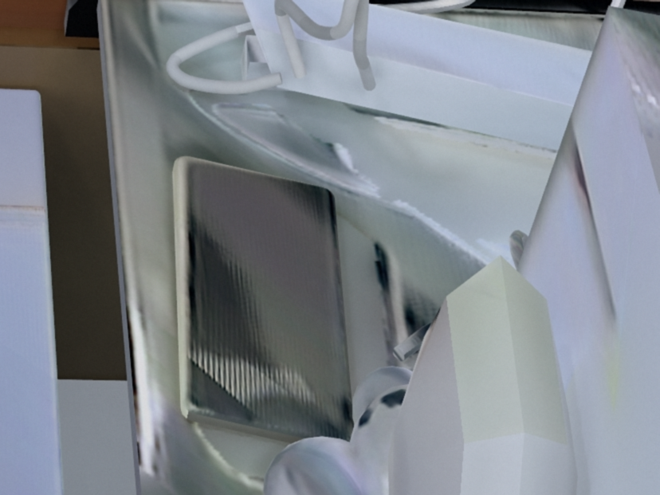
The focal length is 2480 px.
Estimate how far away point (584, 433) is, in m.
1.072
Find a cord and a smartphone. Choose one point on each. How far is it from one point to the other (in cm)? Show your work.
Cord: at (246, 87), depth ≈ 129.8 cm
Smartphone: at (280, 310), depth ≈ 122.0 cm
Difference across the image ≈ 11.8 cm
Depth difference = 129.8 − 122.0 = 7.8 cm
Distance = √(difference across the image² + depth difference²) = √(11.8² + 7.8²) = 14.1 cm
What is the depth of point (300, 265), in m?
1.240
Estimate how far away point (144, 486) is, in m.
1.156
